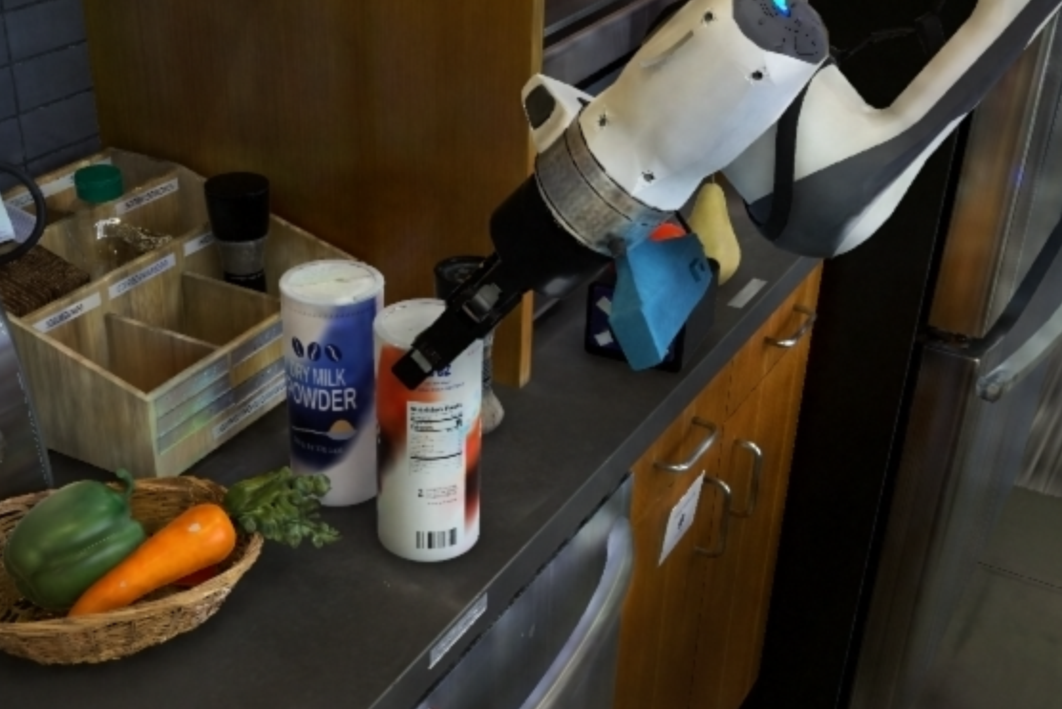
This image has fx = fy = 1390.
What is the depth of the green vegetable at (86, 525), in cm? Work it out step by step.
Physical size ≈ 11.1 cm
Endpoints: (17, 589), (133, 483)
Apparent size = √((133 - 17)² + (589 - 483)²) = 157 px
Depth = focal length · physical size / apparent size = 1390 · 11.1 / 157 = 98.3 cm
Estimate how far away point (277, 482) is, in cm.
95.4
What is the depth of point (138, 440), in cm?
107.5
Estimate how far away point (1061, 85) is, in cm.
160.3
